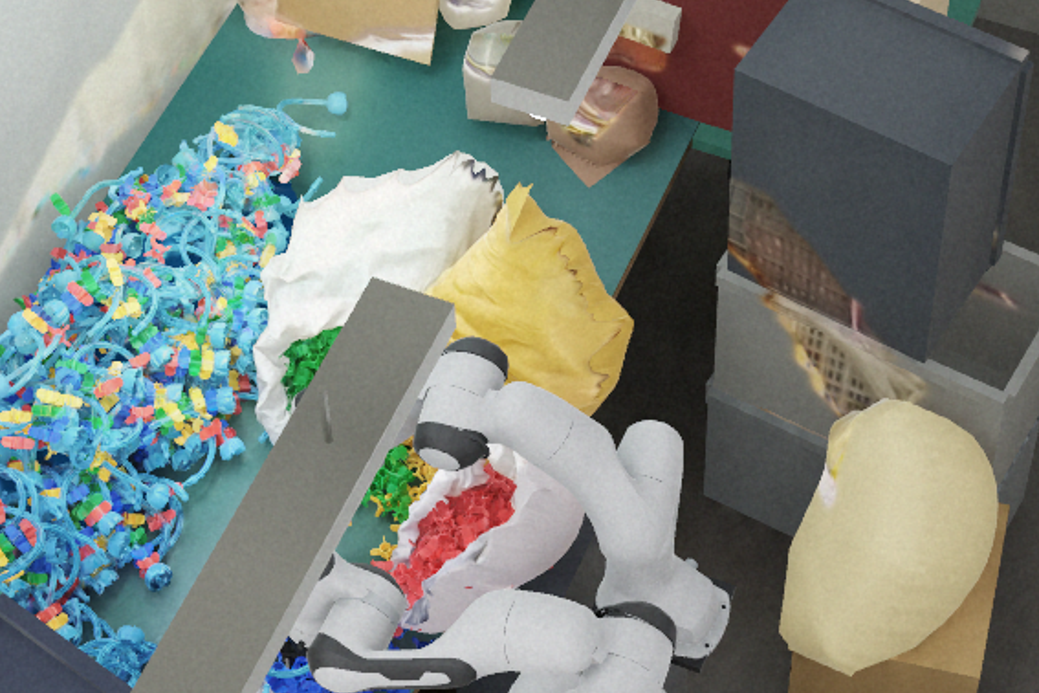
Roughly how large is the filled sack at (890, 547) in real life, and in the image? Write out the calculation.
True span ~ 51.2 cm
Edge pixels: (847, 674), (936, 414)
Span in pixels = sqrt((936 - 847)**2 + (674 - 414)**2) = 275 px
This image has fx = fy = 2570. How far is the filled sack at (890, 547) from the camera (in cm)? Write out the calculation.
Distance from the camera = focal length * true span / span in pixels = 2570 * 51.2 / 275 = 478.5 cm
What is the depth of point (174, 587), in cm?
457.0
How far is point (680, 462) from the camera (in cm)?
408.2
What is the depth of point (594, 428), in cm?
398.1
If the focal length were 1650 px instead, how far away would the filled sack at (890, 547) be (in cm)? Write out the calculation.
Distance from the camera = focal length * true span / span in pixels = 1650 * 51.2 / 275 = 307.2 cm
